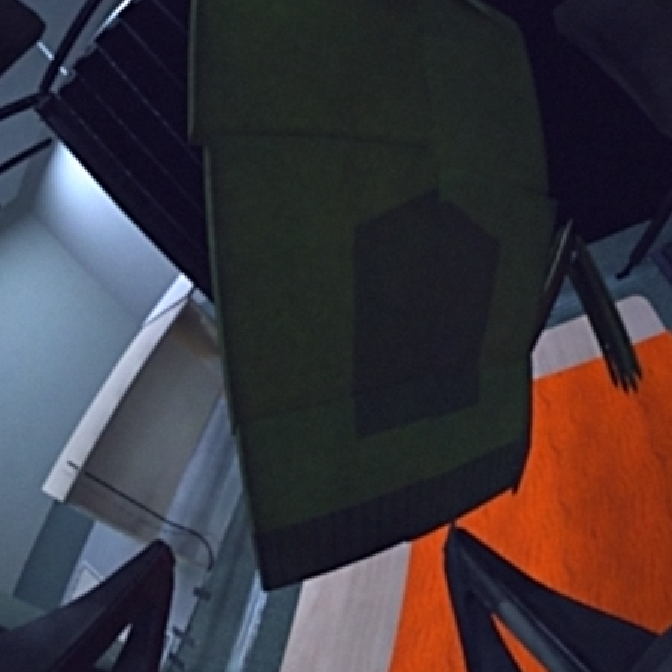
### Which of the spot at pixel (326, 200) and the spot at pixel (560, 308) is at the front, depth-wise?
Pretty sure it's the spot at pixel (326, 200).

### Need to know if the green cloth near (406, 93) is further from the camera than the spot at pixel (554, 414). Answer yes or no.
no

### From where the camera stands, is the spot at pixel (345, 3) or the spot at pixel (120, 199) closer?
Going with the spot at pixel (345, 3).

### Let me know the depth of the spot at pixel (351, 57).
7.9cm, roughly.

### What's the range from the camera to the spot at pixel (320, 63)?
Depth: 7.6cm.

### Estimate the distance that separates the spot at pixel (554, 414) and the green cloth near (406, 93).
Around 36.2cm.

